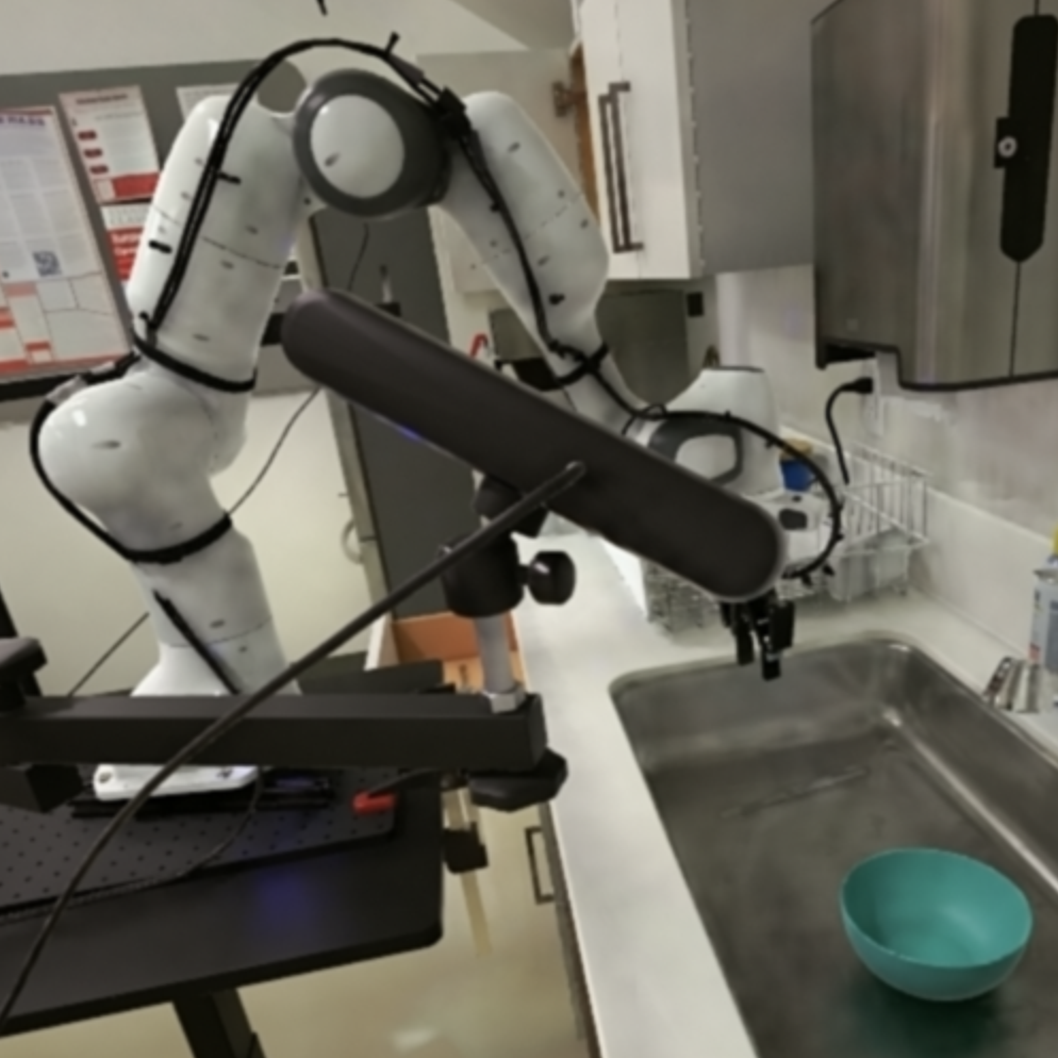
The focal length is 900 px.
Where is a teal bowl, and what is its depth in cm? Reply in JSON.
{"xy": [937, 922], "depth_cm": 90.3}
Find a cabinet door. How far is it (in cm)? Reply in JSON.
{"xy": [648, 15], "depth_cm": 121.4}
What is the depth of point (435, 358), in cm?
27.1
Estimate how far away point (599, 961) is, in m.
0.708
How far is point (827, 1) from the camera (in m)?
1.139
